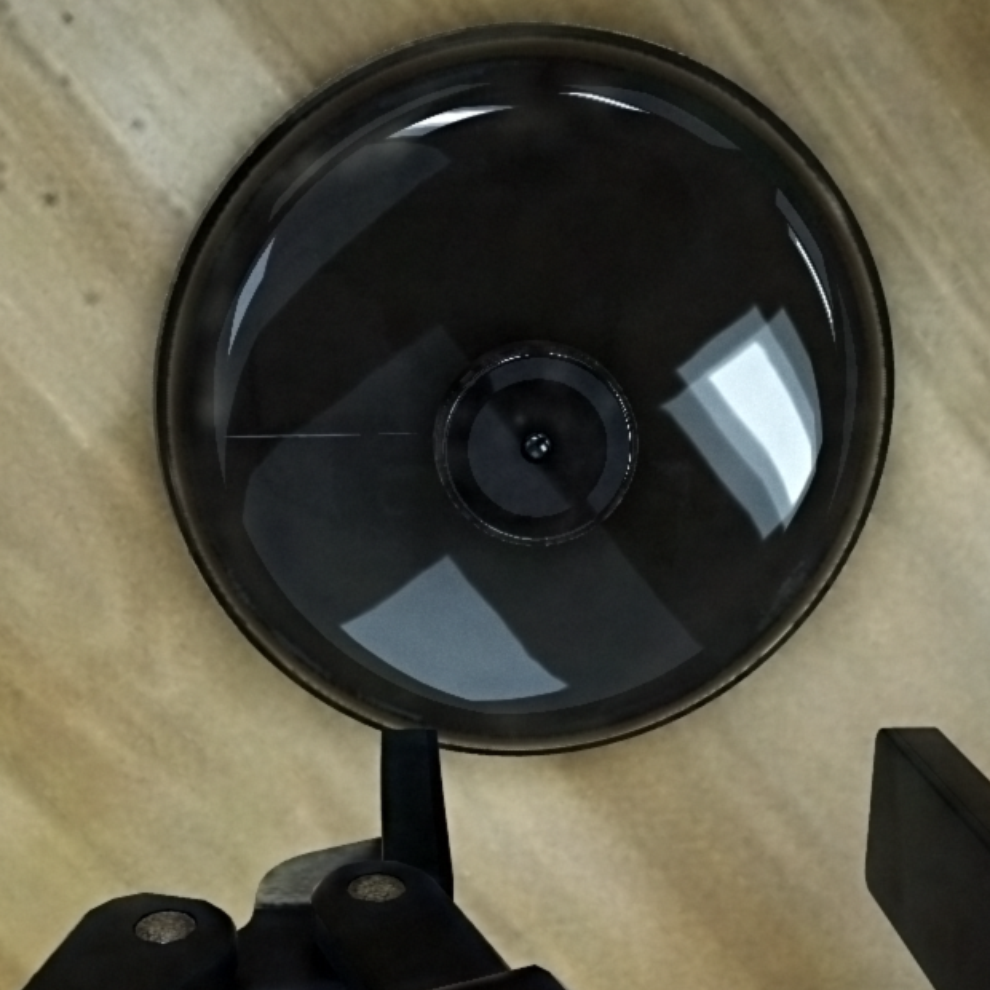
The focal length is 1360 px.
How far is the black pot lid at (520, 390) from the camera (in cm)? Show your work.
Actual size ≈ 11.9 cm
Opposite edges: (260, 651), (786, 124)
Apparent size = √((786 − 260)² + (651 − 124)²) = 745 px
Depth = focal length × actual size ÷ apparent size = 1360 × 11.9 ÷ 745 = 21.7 cm
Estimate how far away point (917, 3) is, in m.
0.213
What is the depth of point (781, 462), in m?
0.218
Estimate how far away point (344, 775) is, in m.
0.253
